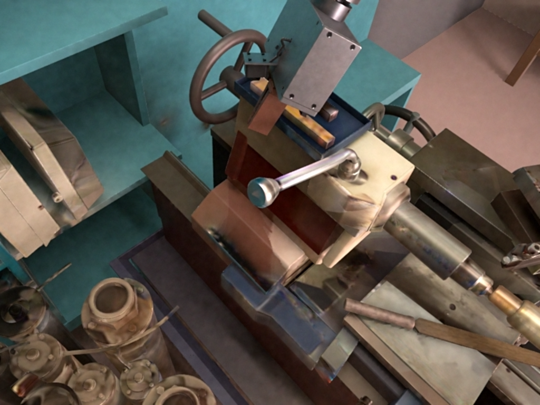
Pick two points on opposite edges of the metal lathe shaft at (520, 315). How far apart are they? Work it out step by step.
True span ≈ 3.7 cm
Endpoints: (511, 326), (531, 302)
Span in the image = √((531 − 511)² + (326 − 302)²) = 31 px
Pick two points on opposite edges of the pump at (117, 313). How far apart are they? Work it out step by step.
True span ≈ 12.3 cm
Endpoints: (100, 282), (132, 338)
Span in the image = √((132 − 100)² + (338 − 282)²) = 64 px
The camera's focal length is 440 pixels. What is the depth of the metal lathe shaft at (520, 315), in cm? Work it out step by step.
Distance = focal length × true span ÷ span in the image = 440 × 3.7 ÷ 31 = 52.5 cm
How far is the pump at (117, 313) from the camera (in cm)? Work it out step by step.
Distance = focal length × true span ÷ span in the image = 440 × 12.3 ÷ 64 = 84.6 cm
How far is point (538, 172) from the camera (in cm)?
59.6
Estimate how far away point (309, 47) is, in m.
0.411
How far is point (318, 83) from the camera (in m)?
0.431
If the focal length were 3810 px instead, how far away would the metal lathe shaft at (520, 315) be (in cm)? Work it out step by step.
Distance = focal length × true span ÷ span in the image = 3810 × 3.7 ÷ 31 = 454.7 cm
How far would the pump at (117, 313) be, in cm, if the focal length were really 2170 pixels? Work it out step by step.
Distance = focal length × true span ÷ span in the image = 2170 × 12.3 ÷ 64 = 417.0 cm
